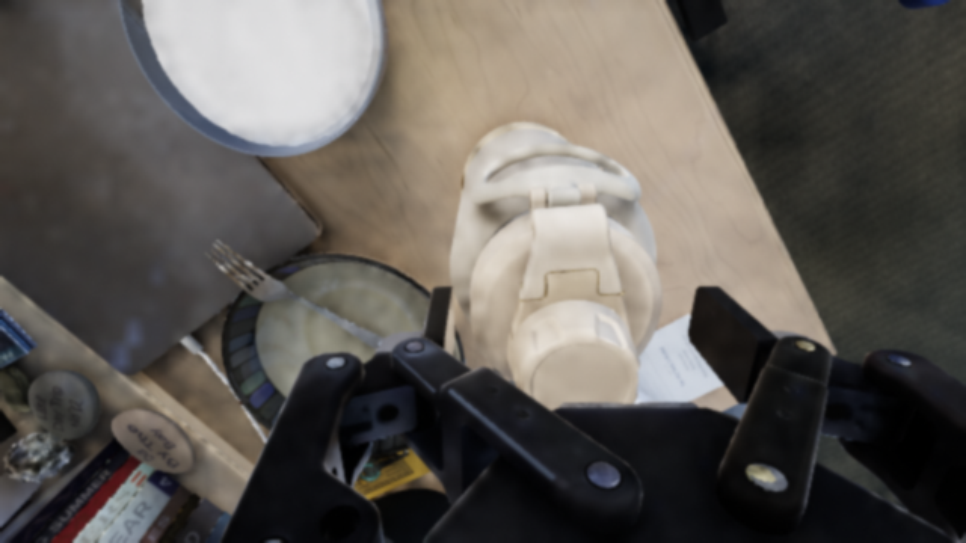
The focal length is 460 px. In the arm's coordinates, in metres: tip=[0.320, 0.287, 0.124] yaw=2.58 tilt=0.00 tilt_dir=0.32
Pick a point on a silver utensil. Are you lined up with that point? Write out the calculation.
Silver utensil: at (276, 288)
Spot straight below the gripper: (522, 179)
Gap right in the picture ≈ -0.192 m
Gap up in the picture ≈ -0.075 m
Picture right, in the arm's axes = (cos(yaw), sin(yaw)) = (cos(2.58), sin(2.58)) = (-0.846, 0.533)
Picture up, in the arm's axes = (-sin(yaw), cos(yaw)) = (-0.533, -0.846)
Move = gap right × picture right + gap up × picture up = -0.192 × (-0.846, 0.533) + (-0.075) × (-0.533, -0.846) = (0.202, -0.039) m
Target = tip + move = (0.320, 0.287) + (0.202, -0.039) = (0.522, 0.248) m
Length of the move = √(0.202² + (-0.039)²) = 0.206 m
Lined up (within 0.02 m)? 0.206 ≥ 0.02, so no
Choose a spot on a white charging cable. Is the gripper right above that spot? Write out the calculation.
White charging cable: at (195, 349)
Spot straight below the gripper: (522, 179)
Gap right in the picture ≈ -0.303 m
Gap up in the picture ≈ -0.159 m
Picture right, in the arm's axes = (cos(yaw), sin(yaw)) = (cos(2.58), sin(2.58)) = (-0.846, 0.533)
Picture up, in the arm's axes = (-sin(yaw), cos(yaw)) = (-0.533, -0.846)
Move = gap right × picture right + gap up × picture up = -0.303 × (-0.846, 0.533) + (-0.159) × (-0.533, -0.846) = (0.341, -0.027) m
Target = tip + move = (0.320, 0.287) + (0.341, -0.027) = (0.661, 0.260) m
Length of the move = √(0.341² + (-0.027)²) = 0.342 m
Lined up (within 0.02 m)? 0.342 ≥ 0.02, so no
